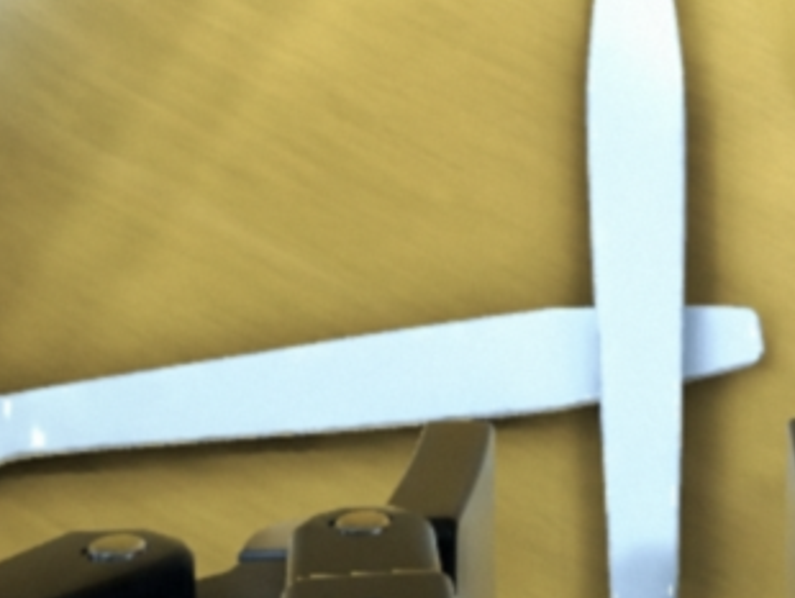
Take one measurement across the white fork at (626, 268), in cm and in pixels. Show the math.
Physical span ≈ 1.2 cm
Edges: (593, 268), (684, 268)
Span in pixels = 684 - 593 = 91 px
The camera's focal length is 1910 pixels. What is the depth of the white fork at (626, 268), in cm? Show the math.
Depth = focal length · physical span / span in pixels = 1910 · 1.2 / 91 = 25.2 cm
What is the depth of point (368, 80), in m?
0.268
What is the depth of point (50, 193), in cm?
26.4
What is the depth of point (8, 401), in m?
0.246
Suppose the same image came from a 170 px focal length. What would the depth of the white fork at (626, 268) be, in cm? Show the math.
Depth = focal length · physical span / span in pixels = 170 · 1.2 / 91 = 2.2 cm
